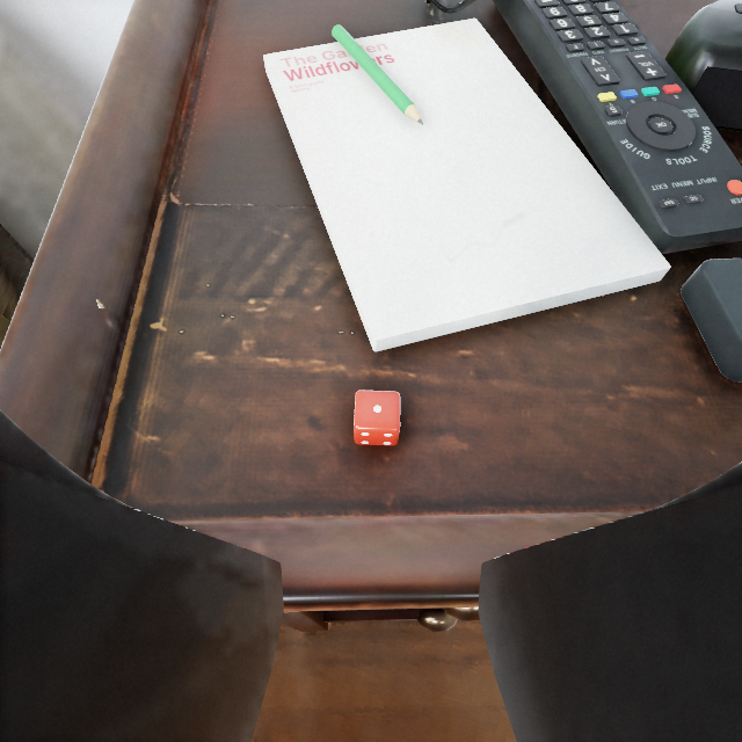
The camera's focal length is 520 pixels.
So is the white notepad at <511, 187> left of the fingers, or right of them?
(A) right
(B) left
Answer: (A)
how far r the fingers from the green writing utensil at <363, 60>
(A) 35in
(B) 19in
(C) 66in
(D) 10in
Answer: (D)
To reach pixel <407, 358>, how far do I go left or right, up or down, forward or back? A rough figure will do.
Answer: Right 0in; up 1in; forward 4in
How far left or right of the fingertips is pixel <320, 82>?
(A) right 1in
(B) left 1in
Answer: (B)
